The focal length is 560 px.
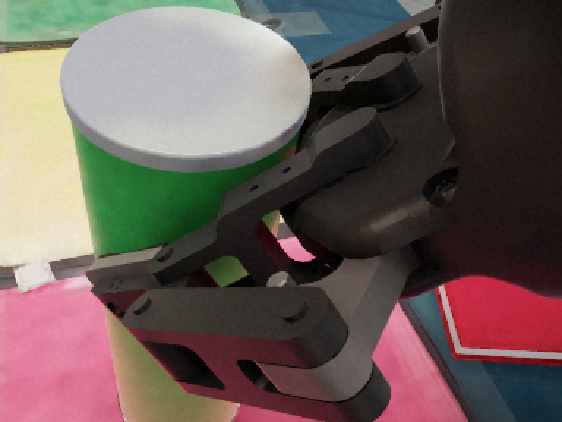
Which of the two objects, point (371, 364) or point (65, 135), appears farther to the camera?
point (65, 135)

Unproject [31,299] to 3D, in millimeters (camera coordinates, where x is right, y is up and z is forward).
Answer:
(-163, -58, 358)

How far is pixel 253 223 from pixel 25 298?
282 millimetres

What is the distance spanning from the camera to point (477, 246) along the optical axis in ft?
0.341

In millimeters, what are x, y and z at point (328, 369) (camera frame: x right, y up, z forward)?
(8, -26, 95)

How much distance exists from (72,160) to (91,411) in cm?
21.6

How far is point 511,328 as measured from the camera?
0.372m

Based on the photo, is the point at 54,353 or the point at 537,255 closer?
the point at 537,255

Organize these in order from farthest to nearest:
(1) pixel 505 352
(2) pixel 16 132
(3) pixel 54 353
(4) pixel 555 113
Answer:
(2) pixel 16 132, (1) pixel 505 352, (3) pixel 54 353, (4) pixel 555 113

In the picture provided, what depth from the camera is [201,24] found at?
0.552 ft

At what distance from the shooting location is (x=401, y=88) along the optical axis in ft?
0.464

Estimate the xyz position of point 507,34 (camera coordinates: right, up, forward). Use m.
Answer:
(0.036, 0.028, 0.093)

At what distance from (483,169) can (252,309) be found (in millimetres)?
47

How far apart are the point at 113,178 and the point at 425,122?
0.077 metres

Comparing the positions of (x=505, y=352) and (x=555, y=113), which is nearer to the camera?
(x=555, y=113)

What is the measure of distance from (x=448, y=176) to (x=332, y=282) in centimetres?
3.0

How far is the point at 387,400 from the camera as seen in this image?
0.335ft

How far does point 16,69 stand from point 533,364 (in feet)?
1.648

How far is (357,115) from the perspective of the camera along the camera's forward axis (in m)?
0.129

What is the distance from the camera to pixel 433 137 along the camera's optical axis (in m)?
0.120

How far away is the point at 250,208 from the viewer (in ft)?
0.429

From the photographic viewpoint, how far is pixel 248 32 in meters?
0.169

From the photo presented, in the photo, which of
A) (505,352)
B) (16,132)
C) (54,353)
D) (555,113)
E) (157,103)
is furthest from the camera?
(16,132)
